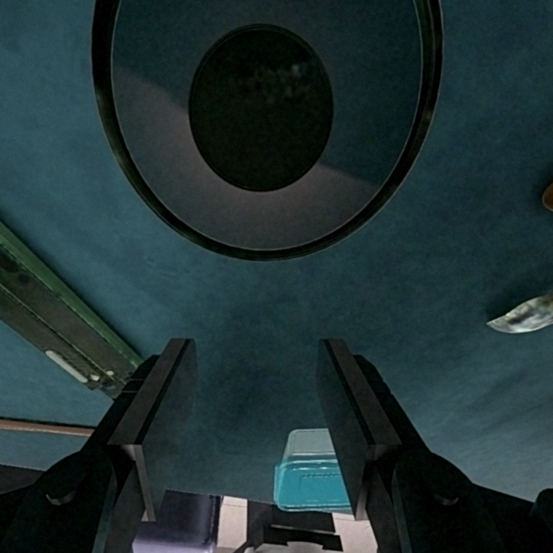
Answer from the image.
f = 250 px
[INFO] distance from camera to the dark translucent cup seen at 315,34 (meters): 0.108
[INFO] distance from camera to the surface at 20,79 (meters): 0.120
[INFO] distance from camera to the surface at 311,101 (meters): 0.138
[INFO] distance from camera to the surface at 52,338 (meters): 0.200
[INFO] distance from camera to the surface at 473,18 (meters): 0.127
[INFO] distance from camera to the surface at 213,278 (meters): 0.199
